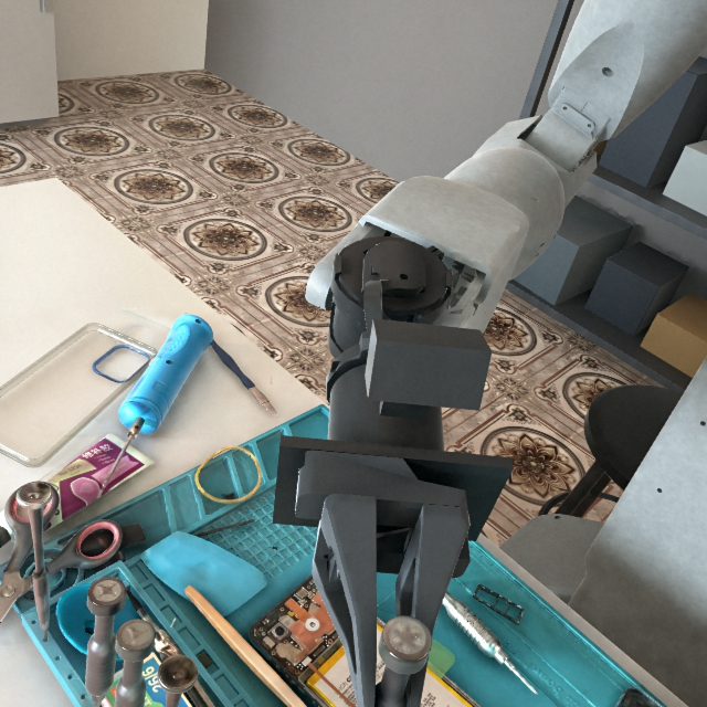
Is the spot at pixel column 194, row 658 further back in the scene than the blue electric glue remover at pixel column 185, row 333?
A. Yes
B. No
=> B.
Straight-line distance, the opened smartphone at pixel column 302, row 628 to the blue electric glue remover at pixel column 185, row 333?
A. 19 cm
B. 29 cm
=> B.
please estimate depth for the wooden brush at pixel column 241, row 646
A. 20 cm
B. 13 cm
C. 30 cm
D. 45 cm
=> D.
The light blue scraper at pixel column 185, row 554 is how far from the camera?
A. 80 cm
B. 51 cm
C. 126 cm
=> B.
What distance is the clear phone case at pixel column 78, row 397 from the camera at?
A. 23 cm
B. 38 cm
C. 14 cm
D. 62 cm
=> D.
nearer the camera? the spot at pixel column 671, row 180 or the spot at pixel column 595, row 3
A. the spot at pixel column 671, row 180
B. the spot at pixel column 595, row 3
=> B.
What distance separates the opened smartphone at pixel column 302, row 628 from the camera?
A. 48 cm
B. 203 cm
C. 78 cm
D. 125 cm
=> A.
